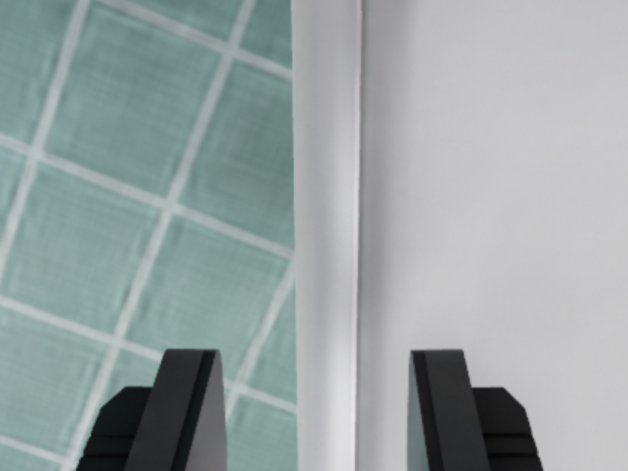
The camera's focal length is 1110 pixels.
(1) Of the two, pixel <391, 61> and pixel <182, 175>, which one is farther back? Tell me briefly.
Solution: Of the two, pixel <391, 61> and pixel <182, 175>, the farther is pixel <182, 175>.
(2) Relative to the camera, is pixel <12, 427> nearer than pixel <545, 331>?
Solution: No.
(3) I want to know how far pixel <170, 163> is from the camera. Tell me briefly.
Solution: The distance between the lens and pixel <170, 163> is 30.8 cm.
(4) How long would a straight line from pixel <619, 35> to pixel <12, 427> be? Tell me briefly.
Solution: Taking depth into account, pixel <619, 35> and pixel <12, 427> are 25.7 cm apart.
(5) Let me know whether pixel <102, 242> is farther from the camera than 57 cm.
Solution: No.
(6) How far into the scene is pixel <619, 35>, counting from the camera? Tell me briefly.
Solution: The z-distance from the camera to pixel <619, 35> is 14.4 cm.
